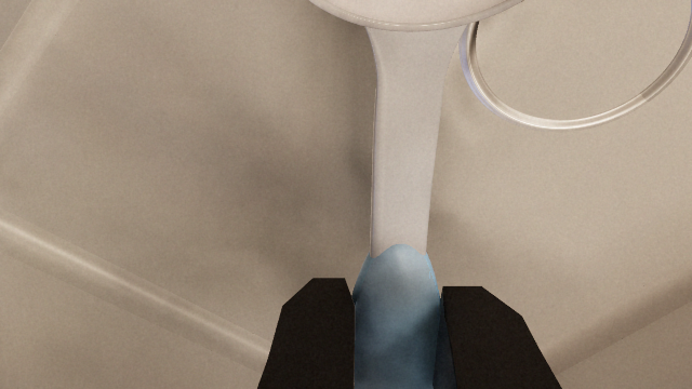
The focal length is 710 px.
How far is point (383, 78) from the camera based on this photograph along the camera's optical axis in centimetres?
9.2

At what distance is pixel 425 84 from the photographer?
93 mm

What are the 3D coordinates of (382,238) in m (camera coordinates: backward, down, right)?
(-0.110, 0.007, 0.006)

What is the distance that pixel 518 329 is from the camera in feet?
0.367

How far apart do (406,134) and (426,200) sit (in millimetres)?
13

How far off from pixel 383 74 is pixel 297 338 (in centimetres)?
4.3

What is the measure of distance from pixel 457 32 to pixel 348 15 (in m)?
0.014

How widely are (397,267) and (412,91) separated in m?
0.031

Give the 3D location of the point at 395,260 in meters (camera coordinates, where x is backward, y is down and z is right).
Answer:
(-0.111, 0.010, 0.008)

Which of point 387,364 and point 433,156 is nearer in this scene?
point 433,156

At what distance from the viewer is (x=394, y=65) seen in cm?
9.0

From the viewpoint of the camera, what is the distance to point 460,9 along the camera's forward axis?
0.280ft

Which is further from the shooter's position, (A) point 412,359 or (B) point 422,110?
(A) point 412,359

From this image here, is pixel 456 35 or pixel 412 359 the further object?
pixel 412 359

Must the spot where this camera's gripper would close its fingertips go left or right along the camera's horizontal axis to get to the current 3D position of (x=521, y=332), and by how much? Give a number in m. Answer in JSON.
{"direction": "right", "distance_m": 0.019}

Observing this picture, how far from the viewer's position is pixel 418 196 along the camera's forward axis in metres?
0.105

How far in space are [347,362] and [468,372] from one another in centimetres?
1.8

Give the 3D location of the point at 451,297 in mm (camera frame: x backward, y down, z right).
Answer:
(-118, 17, 17)

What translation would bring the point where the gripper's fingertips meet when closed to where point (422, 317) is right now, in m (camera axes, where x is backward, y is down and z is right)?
(0.009, -0.002, 0.004)

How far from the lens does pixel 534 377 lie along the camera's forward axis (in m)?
0.103

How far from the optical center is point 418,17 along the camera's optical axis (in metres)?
0.086

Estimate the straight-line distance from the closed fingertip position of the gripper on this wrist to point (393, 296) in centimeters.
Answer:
1.4

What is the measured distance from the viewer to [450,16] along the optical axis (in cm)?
8.5
